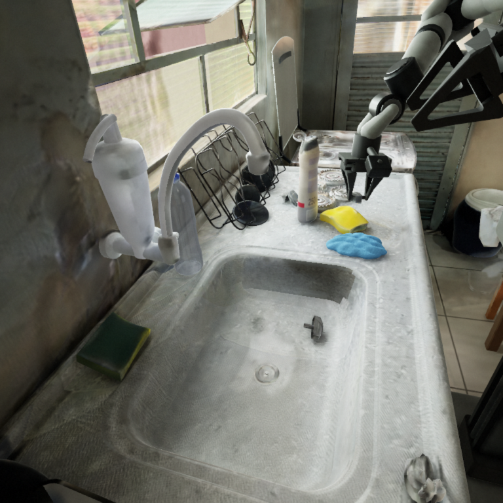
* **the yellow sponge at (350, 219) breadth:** 10.2 centimetres.
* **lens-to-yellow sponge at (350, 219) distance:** 85.6 centimetres.
